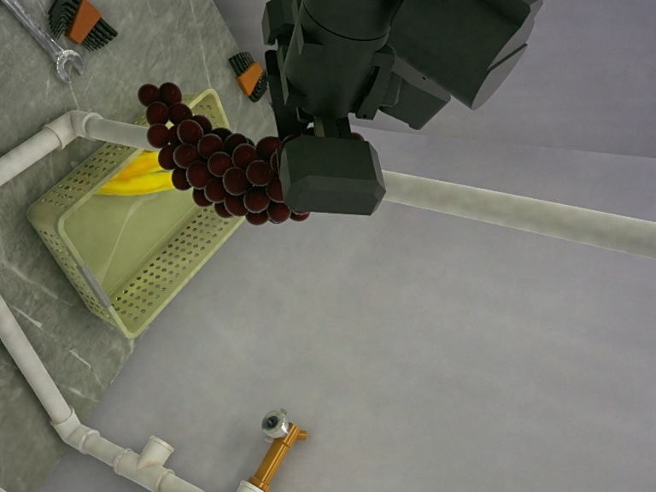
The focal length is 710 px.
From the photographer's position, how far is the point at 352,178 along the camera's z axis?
0.427m

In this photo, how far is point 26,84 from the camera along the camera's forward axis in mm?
815

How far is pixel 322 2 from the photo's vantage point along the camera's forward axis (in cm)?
40.5

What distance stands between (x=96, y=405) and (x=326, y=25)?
76.4 cm

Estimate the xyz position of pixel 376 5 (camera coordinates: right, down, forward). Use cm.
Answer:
(2.7, -13.6, 39.9)

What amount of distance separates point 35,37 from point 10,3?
45 millimetres

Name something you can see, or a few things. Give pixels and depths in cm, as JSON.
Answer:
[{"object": "green plastic basket", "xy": [120, 225], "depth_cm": 96.7}, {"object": "silver wrench", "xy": [31, 23], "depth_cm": 79.6}, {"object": "dark red grapes", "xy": [219, 174], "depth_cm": 53.3}]

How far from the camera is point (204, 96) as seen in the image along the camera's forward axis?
938mm

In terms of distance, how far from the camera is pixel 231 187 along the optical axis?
524 millimetres

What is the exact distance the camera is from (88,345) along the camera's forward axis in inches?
38.16

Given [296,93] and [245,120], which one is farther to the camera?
[245,120]

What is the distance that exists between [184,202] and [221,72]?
8.14 inches

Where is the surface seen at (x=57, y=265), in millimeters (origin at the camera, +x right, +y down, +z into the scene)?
(-344, 24, 901)

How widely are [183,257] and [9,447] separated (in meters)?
0.330

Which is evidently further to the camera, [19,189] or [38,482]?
[38,482]

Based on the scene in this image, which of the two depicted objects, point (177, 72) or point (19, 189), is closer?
point (19, 189)

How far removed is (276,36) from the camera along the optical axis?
0.508 metres

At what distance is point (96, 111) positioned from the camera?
90.2cm
